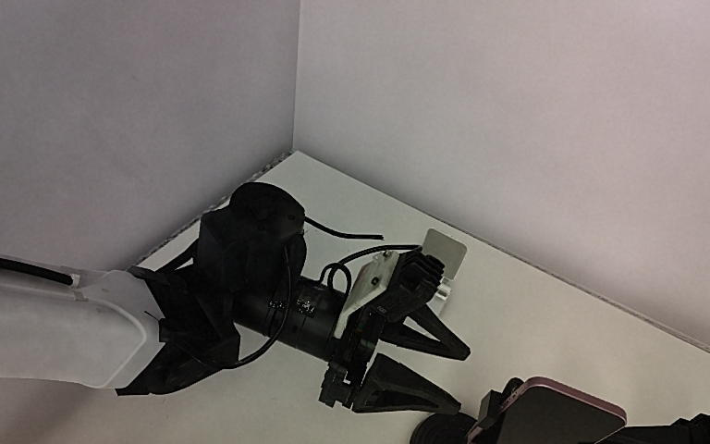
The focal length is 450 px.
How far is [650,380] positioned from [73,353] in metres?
0.731

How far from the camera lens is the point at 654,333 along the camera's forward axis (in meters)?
0.726

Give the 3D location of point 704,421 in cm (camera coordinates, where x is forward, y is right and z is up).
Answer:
(36.9, 28.4, -16.2)

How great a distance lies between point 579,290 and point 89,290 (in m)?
0.740

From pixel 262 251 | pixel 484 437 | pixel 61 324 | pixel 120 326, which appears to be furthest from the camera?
pixel 484 437

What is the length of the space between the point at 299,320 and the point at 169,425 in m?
0.292

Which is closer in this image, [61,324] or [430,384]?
[61,324]

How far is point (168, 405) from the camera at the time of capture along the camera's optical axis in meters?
0.539

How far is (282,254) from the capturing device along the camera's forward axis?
31.6cm

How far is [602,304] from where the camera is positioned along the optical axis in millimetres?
754

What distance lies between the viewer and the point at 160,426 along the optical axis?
521mm

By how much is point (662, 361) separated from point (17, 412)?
864mm

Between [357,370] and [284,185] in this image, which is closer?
[357,370]

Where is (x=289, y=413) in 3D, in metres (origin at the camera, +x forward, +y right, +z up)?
(0.553, -0.079, -0.232)

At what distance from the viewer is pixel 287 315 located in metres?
0.315

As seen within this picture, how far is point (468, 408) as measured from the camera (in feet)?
1.936

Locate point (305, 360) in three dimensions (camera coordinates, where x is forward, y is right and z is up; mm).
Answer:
(606, -66, -184)

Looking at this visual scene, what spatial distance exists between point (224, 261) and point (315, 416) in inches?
13.15

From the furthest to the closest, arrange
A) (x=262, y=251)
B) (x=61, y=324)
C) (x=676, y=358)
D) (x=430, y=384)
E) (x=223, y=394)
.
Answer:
(x=676, y=358)
(x=223, y=394)
(x=430, y=384)
(x=262, y=251)
(x=61, y=324)

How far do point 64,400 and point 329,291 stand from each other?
38.8 cm

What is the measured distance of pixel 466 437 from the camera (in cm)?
49.3

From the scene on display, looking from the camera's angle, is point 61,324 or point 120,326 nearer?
point 61,324

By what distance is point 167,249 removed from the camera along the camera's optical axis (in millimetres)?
709
